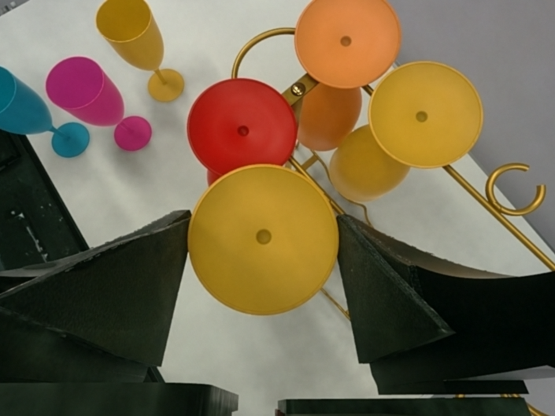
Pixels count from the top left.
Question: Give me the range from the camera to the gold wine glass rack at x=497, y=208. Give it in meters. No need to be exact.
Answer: ~0.19 metres

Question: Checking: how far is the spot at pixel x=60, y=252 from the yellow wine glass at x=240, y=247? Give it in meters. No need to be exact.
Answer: ~0.54 metres

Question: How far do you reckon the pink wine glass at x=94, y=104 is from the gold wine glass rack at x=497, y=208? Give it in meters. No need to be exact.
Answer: ~0.48 metres

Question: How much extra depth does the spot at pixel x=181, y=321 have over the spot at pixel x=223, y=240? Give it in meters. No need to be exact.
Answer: ~0.35 metres

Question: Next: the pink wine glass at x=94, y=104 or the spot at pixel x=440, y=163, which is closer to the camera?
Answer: the spot at pixel x=440, y=163

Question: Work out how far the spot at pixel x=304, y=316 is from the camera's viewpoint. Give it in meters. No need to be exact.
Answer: ~0.49 metres

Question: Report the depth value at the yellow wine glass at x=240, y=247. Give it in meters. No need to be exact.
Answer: ~0.14 metres

